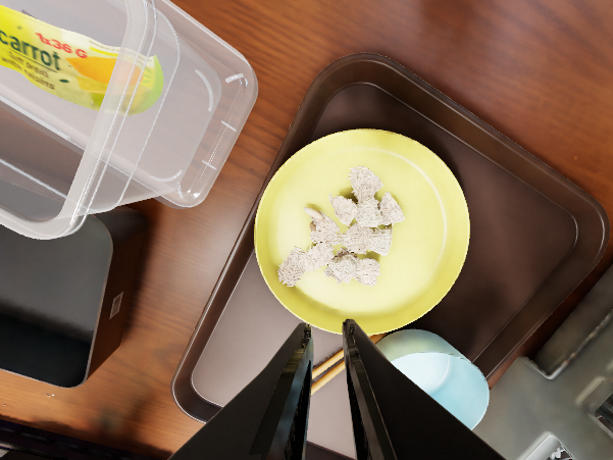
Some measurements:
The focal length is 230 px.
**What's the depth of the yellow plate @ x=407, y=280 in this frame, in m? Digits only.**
0.213

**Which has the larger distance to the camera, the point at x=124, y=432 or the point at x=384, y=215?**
point at x=124, y=432

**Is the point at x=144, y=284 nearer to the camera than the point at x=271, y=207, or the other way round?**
point at x=271, y=207

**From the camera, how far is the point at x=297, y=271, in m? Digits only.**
0.220

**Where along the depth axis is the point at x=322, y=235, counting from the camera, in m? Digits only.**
0.208

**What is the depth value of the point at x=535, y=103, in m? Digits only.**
0.170

